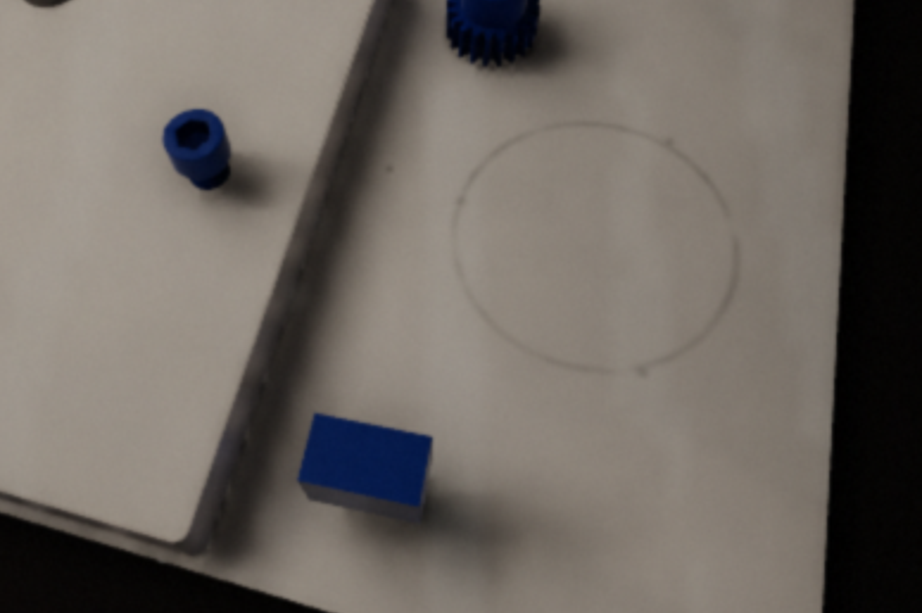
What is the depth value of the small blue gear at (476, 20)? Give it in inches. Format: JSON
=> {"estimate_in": 8.4}
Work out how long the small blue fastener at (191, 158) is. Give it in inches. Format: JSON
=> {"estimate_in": 0.7}
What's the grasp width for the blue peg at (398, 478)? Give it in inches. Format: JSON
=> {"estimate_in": 0.8}
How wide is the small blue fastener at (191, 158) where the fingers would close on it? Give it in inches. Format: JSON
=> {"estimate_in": 0.5}
